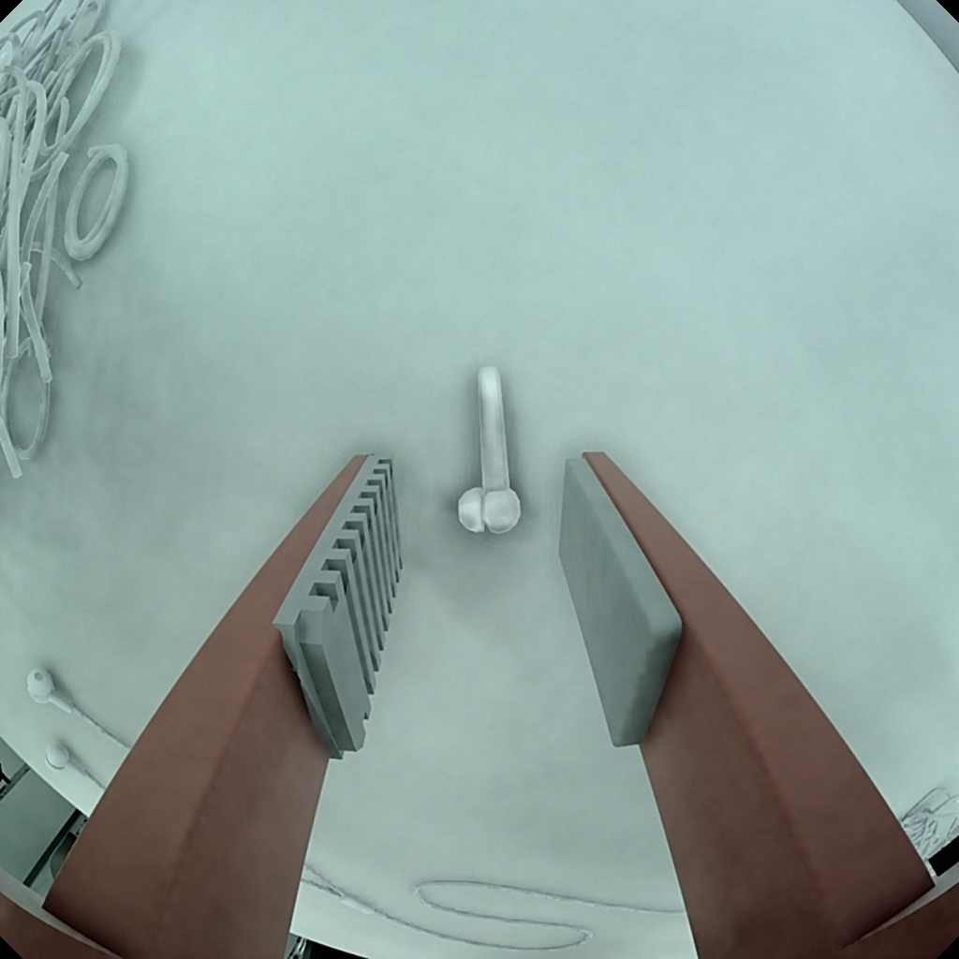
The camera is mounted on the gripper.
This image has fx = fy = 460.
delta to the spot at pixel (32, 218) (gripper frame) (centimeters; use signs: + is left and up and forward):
[10.4, 6.8, 1.0]
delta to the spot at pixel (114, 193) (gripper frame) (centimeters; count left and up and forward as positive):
[8.3, 6.8, 2.0]
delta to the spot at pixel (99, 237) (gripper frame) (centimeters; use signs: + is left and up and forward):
[8.7, 5.8, 1.8]
